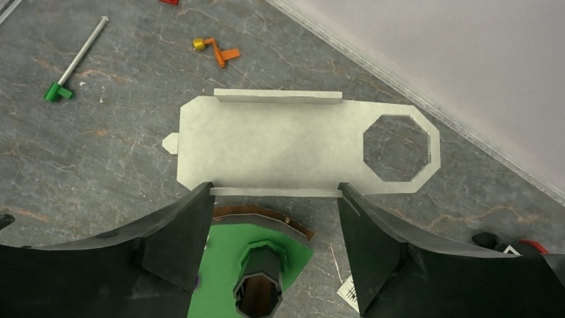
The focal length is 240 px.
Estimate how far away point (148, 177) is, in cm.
41.0
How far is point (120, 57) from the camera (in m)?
0.428
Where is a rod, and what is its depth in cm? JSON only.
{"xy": [54, 93], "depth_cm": 40.6}
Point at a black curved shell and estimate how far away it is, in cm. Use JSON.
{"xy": [268, 224], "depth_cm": 31.7}
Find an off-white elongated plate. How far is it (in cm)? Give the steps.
Pixel: (292, 135)
Edges: (162, 141), (439, 145)
Apparent size = sqrt((439 - 162)^2 + (145 - 141)^2) = 277 px
Real size ≈ 18.2 cm
Depth = focal length * real size / apparent size = 240 * 18.2 / 277 = 15.8 cm
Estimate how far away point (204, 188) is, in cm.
13.4
